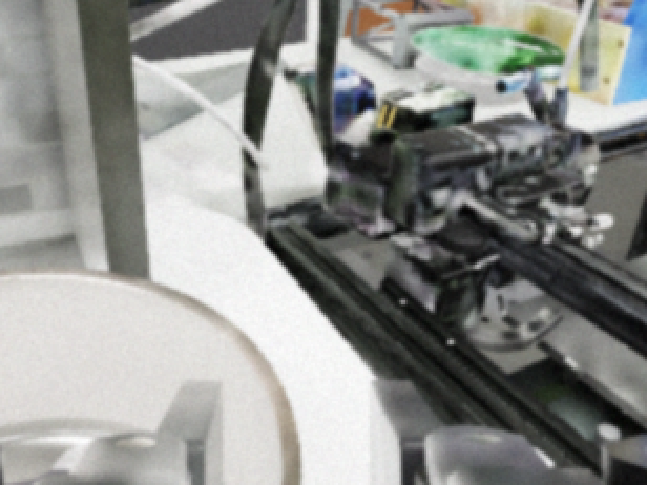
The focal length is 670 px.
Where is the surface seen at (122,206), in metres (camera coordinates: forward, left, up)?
(0.192, 0.059, 0.011)

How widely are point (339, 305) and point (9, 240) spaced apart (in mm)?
151

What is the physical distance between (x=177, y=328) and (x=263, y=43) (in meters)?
0.205

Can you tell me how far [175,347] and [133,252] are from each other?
50 millimetres

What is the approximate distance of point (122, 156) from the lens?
185 millimetres

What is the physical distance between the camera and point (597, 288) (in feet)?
0.946

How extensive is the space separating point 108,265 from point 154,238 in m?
0.088

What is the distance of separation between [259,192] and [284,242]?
31mm

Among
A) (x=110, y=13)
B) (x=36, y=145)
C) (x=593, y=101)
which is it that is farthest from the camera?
(x=593, y=101)

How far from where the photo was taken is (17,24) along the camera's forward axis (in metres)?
0.231

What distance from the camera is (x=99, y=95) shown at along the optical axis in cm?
17.3

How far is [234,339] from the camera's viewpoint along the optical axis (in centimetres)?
14.4

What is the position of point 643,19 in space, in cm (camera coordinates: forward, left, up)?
(56.5, -26.2, 18.4)

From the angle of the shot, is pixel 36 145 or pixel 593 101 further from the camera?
pixel 593 101

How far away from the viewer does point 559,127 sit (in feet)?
1.156

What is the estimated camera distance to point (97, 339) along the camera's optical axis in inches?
6.67

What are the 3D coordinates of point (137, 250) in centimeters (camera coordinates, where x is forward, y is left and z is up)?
(20.1, 5.7, -0.2)

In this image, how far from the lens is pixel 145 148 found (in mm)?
479

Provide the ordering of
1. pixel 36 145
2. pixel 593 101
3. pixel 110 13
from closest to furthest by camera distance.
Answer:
pixel 110 13
pixel 36 145
pixel 593 101

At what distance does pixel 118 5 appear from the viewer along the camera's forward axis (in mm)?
165

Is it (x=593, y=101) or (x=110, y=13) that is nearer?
(x=110, y=13)

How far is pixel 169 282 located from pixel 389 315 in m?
0.108

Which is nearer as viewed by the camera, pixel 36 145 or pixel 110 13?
pixel 110 13
